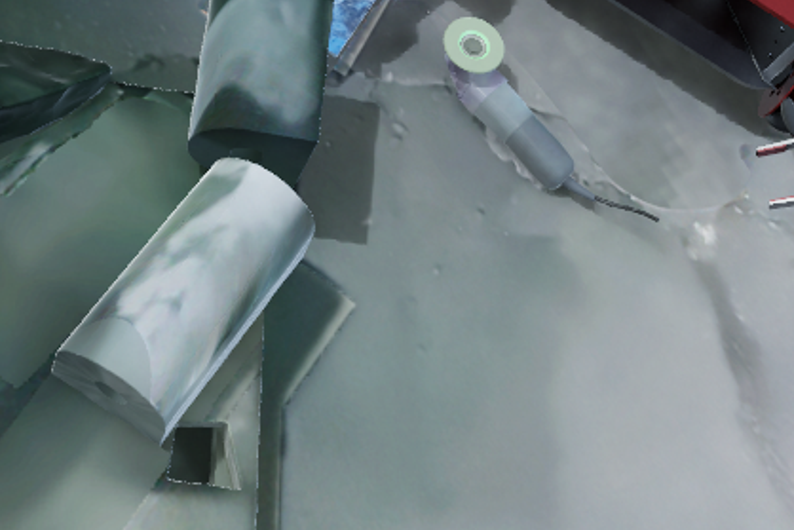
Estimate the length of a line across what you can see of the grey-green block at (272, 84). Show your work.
Physical span ≈ 17.5 cm
Edge pixels: (197, 73), (324, 92)
Span in the image = √((324 - 197)² + (92 - 73)²) = 128 px
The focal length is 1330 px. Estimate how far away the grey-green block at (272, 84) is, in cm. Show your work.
Depth = focal length · physical span / span in the image = 1330 · 17.5 / 128 = 181.8 cm
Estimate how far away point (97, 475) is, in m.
1.666
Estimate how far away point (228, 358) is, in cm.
177.8
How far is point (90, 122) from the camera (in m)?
1.825
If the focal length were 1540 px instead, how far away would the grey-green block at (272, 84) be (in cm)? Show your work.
Depth = focal length · physical span / span in the image = 1540 · 17.5 / 128 = 210.5 cm
